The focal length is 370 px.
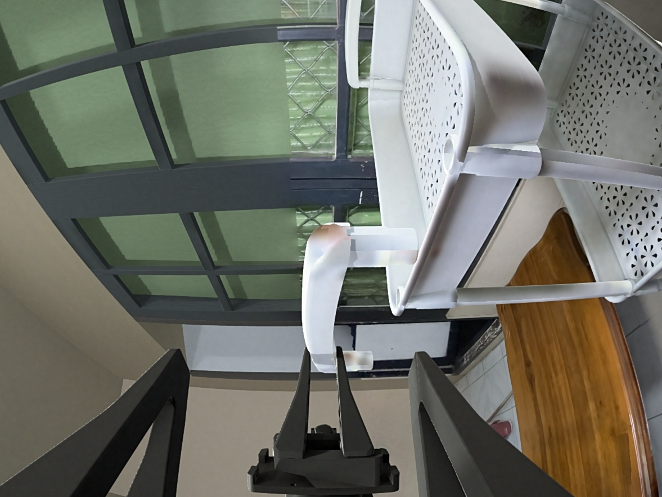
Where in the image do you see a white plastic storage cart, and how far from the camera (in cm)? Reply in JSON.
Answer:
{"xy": [432, 180], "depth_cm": 39.7}

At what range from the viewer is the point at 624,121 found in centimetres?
36.6

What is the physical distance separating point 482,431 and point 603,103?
1.811 feet

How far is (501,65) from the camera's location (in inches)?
6.47

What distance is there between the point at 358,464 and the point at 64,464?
198 millimetres

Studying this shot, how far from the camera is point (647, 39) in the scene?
24.7cm

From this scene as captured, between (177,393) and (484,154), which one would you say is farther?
(484,154)

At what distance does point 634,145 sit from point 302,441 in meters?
0.507

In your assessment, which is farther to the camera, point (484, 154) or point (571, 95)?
point (571, 95)

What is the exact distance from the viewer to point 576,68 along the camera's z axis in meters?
0.450

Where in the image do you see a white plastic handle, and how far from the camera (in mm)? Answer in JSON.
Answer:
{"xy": [326, 258], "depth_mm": 147}

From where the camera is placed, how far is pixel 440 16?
182mm

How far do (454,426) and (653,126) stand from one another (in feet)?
1.571

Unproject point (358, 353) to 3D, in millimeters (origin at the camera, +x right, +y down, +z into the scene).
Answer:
(23, 87, 296)

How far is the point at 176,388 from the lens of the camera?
3.88 inches

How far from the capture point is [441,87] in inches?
13.59

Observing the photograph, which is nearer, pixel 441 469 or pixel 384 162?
pixel 441 469

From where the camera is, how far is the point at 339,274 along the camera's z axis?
157 millimetres

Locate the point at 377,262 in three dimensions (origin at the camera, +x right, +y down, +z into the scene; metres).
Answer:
(0.019, 0.006, 0.151)
